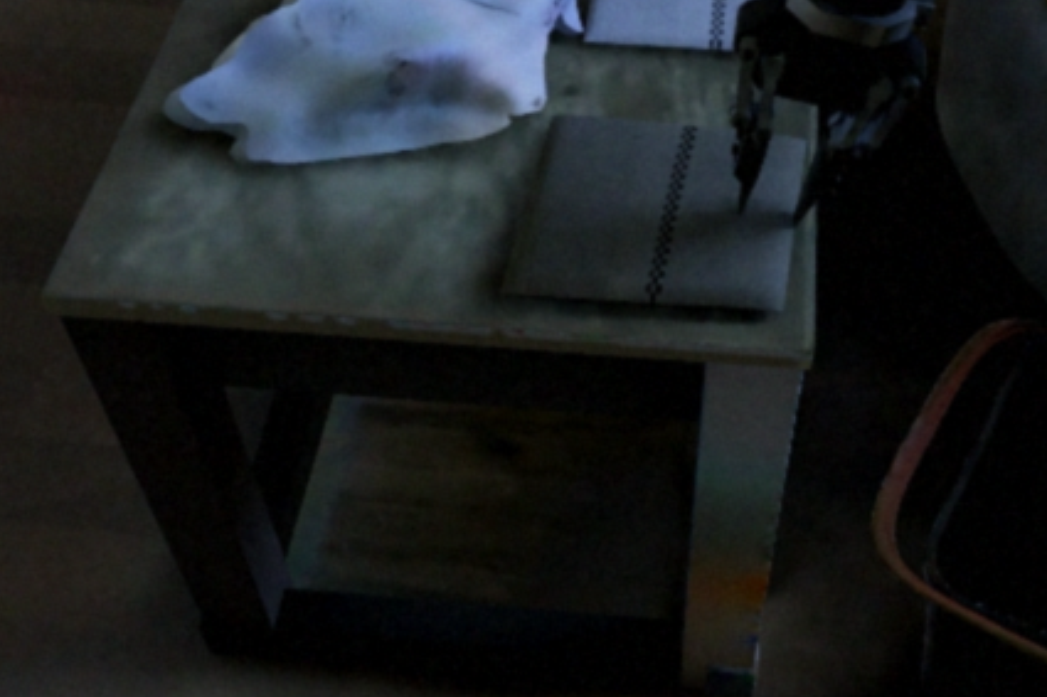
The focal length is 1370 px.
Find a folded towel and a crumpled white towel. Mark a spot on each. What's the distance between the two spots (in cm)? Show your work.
Folded towel: at (619, 203), depth ~ 74.1 cm
Crumpled white towel: at (360, 11), depth ~ 77.9 cm
Offset in the image plane ~ 18.8 cm
Depth offset = 77.9 - 74.1 = 3.8 cm
Straight-line distance = sqrt(offset in the image plane**2 + depth offset**2) = sqrt(18.8**2 + 3.8**2) = 19.2 cm
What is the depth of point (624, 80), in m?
0.828
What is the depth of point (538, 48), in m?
0.819
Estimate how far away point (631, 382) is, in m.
0.740
